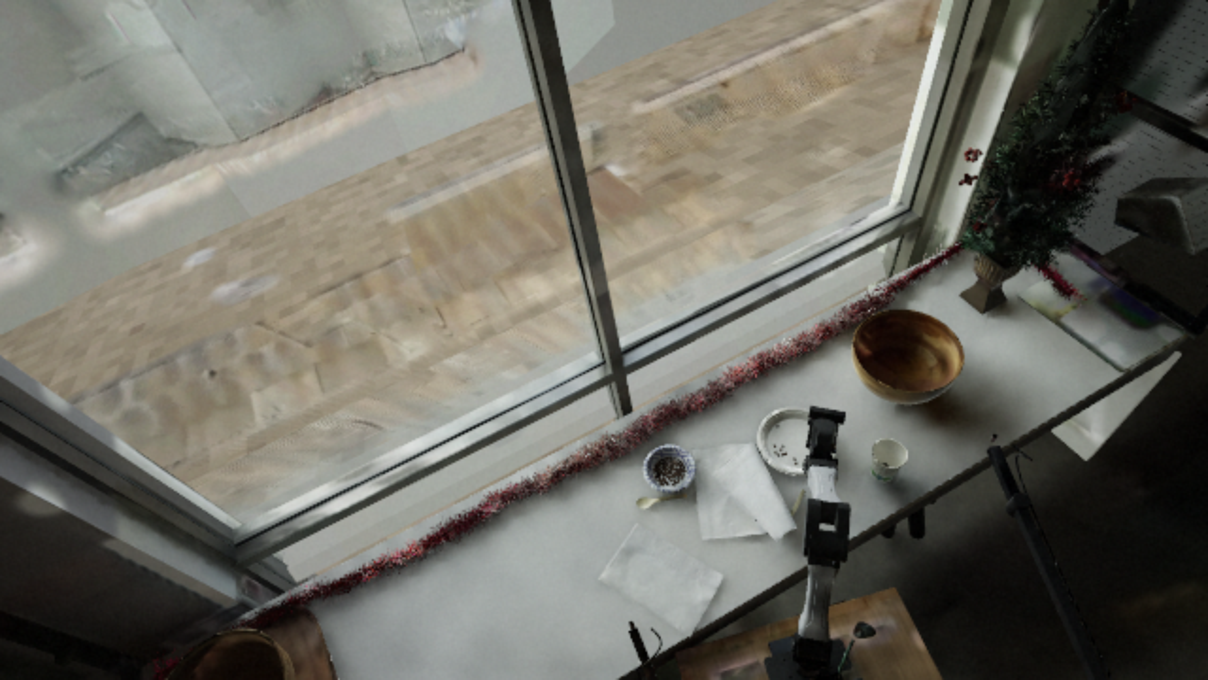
Prompt: Quick one: the wooden bowl at (x=905, y=339) or the white paper towel at (x=650, y=565), which is farther out from the camera?
Response: That's the wooden bowl.

Prompt: Would the wooden bowl at (x=905, y=339) go between two walls 2 feet apart? (yes/no)
Response: Yes

Prompt: Looking at this photo, what's the depth of the white folded paper towel at (x=725, y=492) (feet)?
Response: Its depth is about 6.2 feet.

Prompt: Set the gripper width for the white folded paper towel at (x=725, y=492): how wide is it (feet)?
Response: Maybe 0.7 feet.

Prompt: Can u tell how long the white paper towel at (x=650, y=565) is
(Unit: feet)
Response: Probably 0.9 feet.

Prompt: Would you mind estimating how wide the white paper towel at (x=650, y=565) is (feet)?
Response: That'd be about 0.6 feet.

